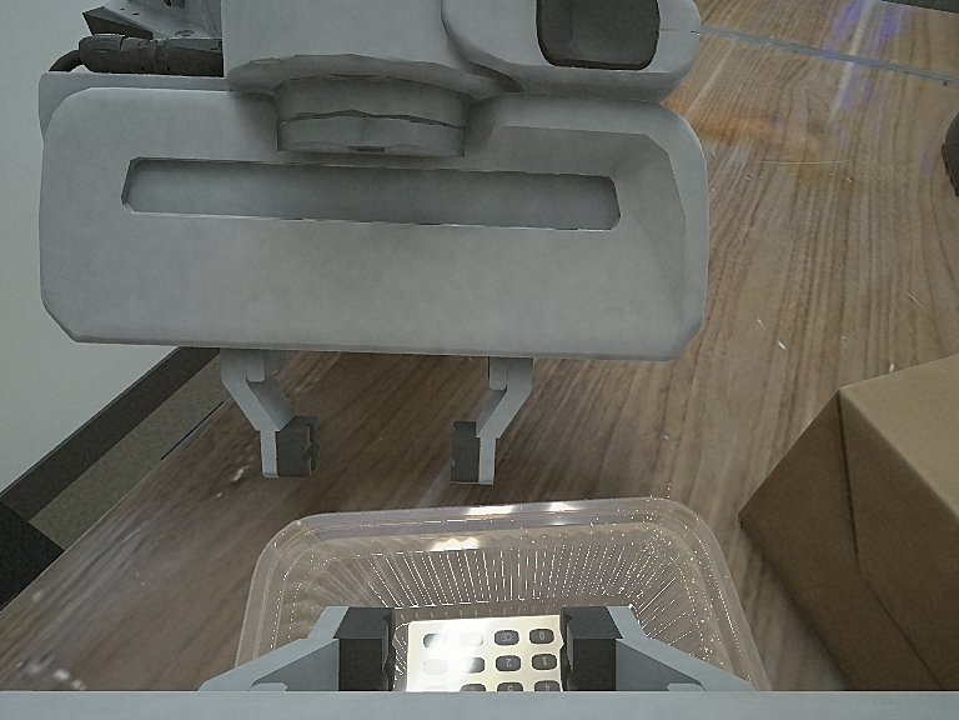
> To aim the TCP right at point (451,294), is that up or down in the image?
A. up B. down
A. up
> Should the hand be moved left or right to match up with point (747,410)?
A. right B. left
A. right
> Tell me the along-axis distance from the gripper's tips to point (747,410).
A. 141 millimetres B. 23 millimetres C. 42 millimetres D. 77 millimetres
A. 141 millimetres
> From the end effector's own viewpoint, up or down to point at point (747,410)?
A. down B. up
B. up
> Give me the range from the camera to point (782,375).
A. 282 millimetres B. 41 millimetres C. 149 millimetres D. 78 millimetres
A. 282 millimetres
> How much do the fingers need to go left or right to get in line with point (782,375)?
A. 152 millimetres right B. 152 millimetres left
A. 152 millimetres right
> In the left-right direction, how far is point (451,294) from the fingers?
8 millimetres left
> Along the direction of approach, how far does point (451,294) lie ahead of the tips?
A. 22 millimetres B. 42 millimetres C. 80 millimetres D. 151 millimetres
B. 42 millimetres
